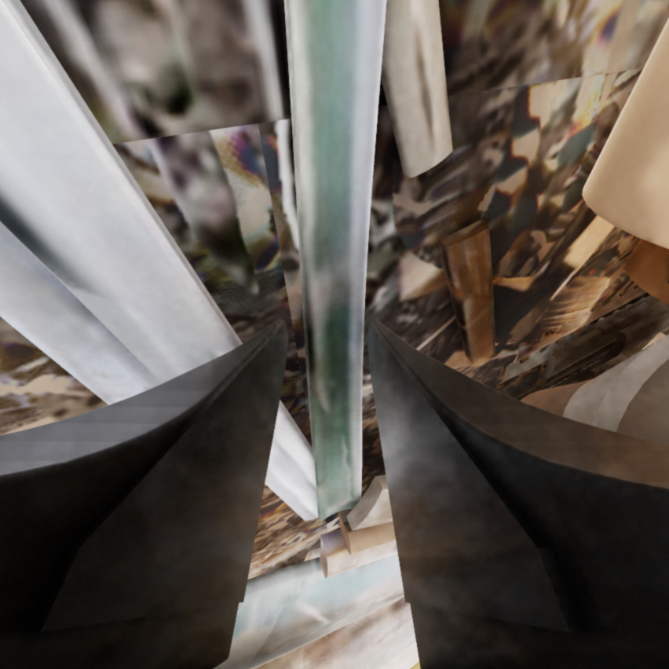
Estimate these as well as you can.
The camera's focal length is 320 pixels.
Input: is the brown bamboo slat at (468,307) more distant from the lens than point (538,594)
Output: yes
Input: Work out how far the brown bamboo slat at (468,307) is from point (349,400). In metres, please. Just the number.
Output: 0.094
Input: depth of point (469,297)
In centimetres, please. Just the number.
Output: 18.0
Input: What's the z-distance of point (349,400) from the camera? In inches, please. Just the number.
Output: 5.8
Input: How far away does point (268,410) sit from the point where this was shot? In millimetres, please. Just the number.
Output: 95
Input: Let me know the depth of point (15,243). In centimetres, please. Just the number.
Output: 7.3
